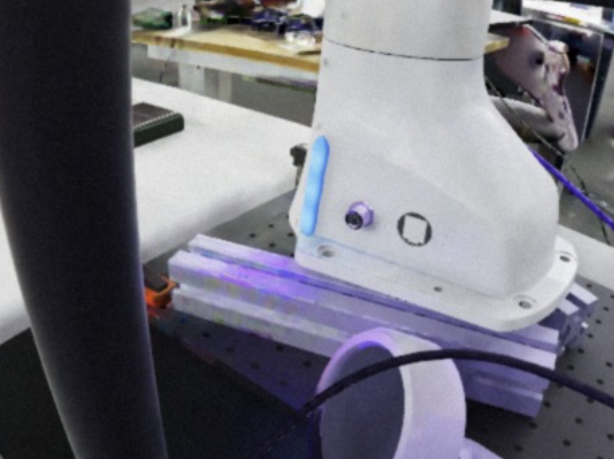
The estimated distance from the surface at [118, 12] to the surface at [406, 261] is 29.1 cm.
Relative to the camera, the surface at [547, 250] sits at a depth of 37.5 cm.
Comparing the surface at [406, 261] and the surface at [175, 314], the smaller distance from the camera belongs to the surface at [406, 261].
The camera's distance to the surface at [410, 16] comes out to 33.5 cm.
